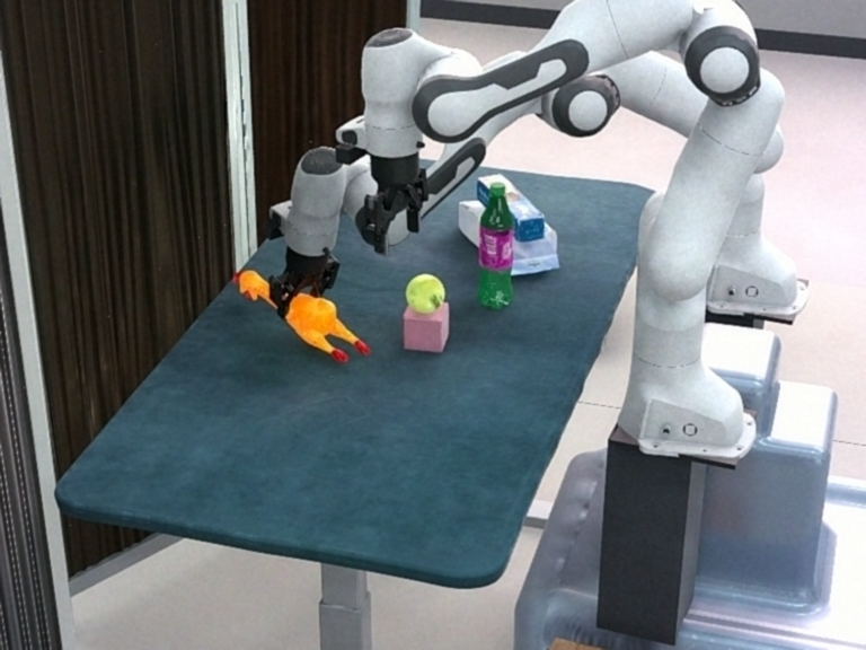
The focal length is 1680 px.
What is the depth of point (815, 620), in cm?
295.1
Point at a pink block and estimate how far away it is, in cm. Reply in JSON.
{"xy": [429, 339], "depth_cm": 295.6}
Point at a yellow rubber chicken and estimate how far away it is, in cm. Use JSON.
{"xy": [312, 314], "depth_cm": 293.3}
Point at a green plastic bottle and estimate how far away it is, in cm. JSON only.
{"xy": [492, 257], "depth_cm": 305.1}
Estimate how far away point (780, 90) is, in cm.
244.9
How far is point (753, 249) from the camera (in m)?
3.073
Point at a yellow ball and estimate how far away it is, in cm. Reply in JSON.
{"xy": [427, 298], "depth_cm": 291.3}
